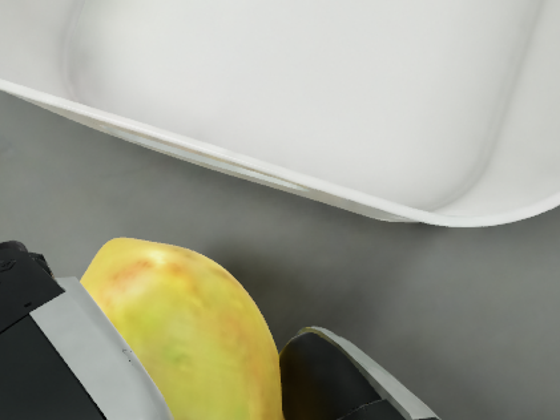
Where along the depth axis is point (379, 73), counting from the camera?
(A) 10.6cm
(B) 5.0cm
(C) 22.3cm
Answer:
C
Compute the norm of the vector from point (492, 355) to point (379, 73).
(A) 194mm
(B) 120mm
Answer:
B
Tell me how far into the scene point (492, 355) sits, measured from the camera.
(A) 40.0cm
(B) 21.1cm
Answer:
B
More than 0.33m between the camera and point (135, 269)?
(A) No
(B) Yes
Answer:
A
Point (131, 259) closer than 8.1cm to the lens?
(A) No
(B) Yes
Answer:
A
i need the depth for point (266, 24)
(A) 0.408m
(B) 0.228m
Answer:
B
